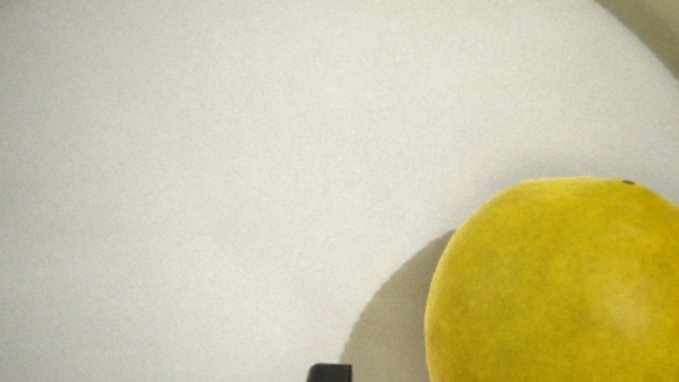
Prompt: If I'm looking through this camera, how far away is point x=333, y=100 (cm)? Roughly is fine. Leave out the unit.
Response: 24

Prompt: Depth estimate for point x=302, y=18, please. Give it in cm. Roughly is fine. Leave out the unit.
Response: 23

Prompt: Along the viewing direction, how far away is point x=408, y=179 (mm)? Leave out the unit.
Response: 238

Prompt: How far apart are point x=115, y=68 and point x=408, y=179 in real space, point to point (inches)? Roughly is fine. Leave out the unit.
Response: 3

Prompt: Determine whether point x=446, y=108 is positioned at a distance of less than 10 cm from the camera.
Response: no

